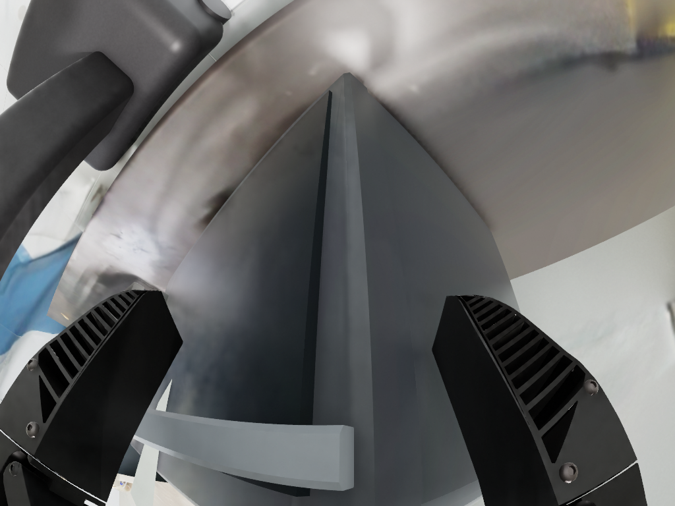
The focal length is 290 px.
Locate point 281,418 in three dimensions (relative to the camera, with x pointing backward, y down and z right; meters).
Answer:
(-0.067, 0.043, -0.015)

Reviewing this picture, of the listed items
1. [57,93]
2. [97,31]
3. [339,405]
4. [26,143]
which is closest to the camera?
[339,405]

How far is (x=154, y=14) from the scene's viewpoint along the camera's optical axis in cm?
31.2

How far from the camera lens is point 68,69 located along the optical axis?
10.72 inches

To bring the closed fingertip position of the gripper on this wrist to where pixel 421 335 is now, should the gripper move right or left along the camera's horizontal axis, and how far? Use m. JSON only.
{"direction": "right", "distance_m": 0.039}

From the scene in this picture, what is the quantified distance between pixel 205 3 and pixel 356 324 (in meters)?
0.679

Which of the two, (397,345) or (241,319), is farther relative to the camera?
(241,319)

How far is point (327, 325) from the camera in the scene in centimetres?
7.9

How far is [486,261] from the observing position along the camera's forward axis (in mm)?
227

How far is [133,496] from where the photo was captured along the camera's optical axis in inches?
4.90

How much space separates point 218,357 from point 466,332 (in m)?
0.101

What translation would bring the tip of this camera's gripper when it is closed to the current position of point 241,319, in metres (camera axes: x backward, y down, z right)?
(-0.016, 0.016, -0.028)

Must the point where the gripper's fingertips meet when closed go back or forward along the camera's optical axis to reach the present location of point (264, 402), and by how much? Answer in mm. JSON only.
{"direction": "back", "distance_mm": 23}

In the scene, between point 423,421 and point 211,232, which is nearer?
point 423,421

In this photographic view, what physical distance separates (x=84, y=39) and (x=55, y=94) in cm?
17.8

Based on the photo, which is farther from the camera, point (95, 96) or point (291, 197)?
point (95, 96)

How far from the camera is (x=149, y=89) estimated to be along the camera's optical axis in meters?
0.422

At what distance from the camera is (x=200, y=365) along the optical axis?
131mm

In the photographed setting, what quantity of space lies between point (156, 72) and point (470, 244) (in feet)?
1.880

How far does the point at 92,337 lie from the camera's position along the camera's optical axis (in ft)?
0.202

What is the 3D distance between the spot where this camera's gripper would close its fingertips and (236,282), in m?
0.055

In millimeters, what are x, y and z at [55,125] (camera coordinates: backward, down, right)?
(-254, -184, -407)

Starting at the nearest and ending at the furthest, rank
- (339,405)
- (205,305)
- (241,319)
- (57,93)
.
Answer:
(339,405), (241,319), (205,305), (57,93)

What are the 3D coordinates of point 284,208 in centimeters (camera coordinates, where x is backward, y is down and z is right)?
(-13.4, -2.1, -2.5)

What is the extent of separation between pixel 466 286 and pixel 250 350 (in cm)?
11.7

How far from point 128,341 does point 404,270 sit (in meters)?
0.091

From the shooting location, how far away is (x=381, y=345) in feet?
0.233
